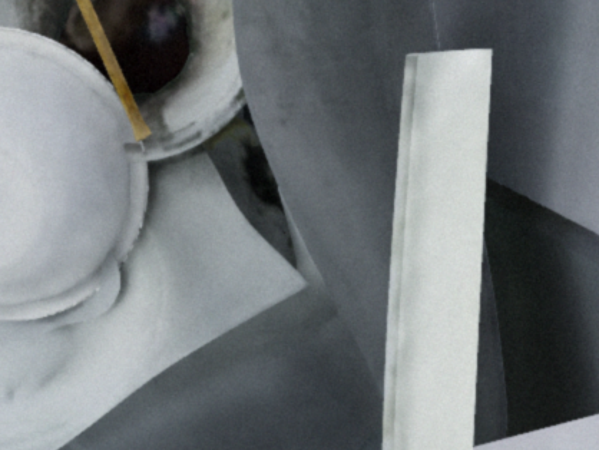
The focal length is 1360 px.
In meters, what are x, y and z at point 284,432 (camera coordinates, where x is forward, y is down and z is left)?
(0.669, 0.102, 0.007)

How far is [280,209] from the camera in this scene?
2.835ft

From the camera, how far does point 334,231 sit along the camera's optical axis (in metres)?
0.583

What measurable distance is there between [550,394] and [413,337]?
22.80 inches

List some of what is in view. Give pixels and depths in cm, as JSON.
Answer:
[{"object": "white bowl", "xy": [16, 141], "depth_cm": 63.6}]

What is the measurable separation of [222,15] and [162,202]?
10.9 centimetres

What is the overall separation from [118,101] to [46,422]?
167 mm

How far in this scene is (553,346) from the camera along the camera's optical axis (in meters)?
0.678

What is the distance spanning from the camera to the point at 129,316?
0.704 m

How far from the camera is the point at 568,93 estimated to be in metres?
0.583

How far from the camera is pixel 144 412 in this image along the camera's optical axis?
0.710 meters

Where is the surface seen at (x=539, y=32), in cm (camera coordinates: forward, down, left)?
(64.6, -8.8, -11.0)

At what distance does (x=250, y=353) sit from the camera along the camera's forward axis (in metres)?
0.760

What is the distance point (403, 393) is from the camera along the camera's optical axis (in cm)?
15.8

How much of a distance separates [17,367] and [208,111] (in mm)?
169
